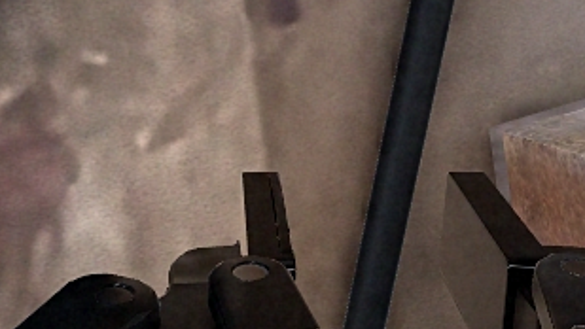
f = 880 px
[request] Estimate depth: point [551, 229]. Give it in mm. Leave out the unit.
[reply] 300
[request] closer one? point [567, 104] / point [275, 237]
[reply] point [275, 237]
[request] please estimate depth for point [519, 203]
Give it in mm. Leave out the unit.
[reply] 315
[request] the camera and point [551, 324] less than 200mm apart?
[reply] yes
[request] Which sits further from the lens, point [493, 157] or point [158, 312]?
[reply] point [493, 157]
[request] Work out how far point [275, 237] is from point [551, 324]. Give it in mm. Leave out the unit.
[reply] 43
